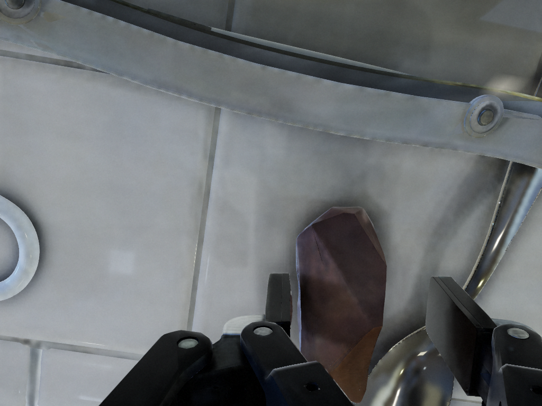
- hand move to the white plastic clothes hanger: Left by 12.0 centimeters, up by 2.2 centimeters, forward by 0.7 centimeters.
- hand move to the point at 183,175: Left by 6.3 centimeters, up by 4.2 centimeters, forward by 1.4 centimeters.
- hand move to the point at 299,175: Left by 2.1 centimeters, up by 4.2 centimeters, forward by 1.6 centimeters.
- hand move to the point at 136,92: Left by 7.8 centimeters, up by 7.2 centimeters, forward by 1.3 centimeters.
